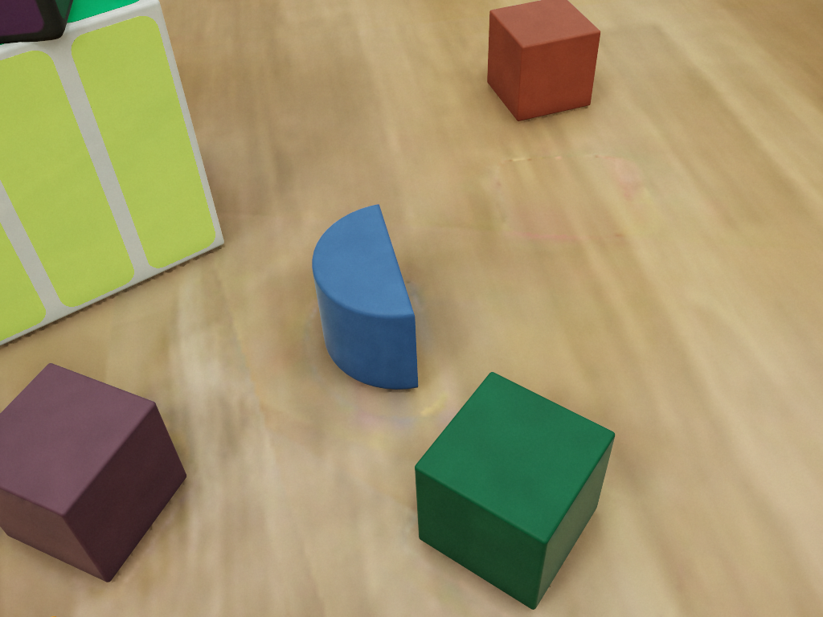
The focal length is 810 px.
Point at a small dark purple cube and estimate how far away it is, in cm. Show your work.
Position in the image: (100, 452)
Edge pixels: (43, 551), (119, 388)
Size in pixels = sqrt((119 - 43)^2 + (551 - 388)^2) = 180 px
Real size: about 3.4 cm
Depth = focal length * real size / size in pixels = 810 * 3.4 / 180 = 15.3 cm
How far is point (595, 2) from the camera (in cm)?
30.9
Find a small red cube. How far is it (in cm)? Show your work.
Position in the image: (539, 60)
Edge pixels: (488, 60), (596, 60)
Size in pixels = 596 - 488 = 108 px
Real size: about 3.5 cm
Depth = focal length * real size / size in pixels = 810 * 3.5 / 108 = 26.2 cm
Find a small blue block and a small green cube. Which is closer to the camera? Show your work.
Small blue block: at (380, 349), depth: about 17.1 cm
Small green cube: at (518, 456), depth: about 13.8 cm
Compare the depths: 13.8 < 17.1
Closer: small green cube
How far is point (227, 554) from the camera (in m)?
0.156
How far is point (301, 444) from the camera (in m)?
0.173
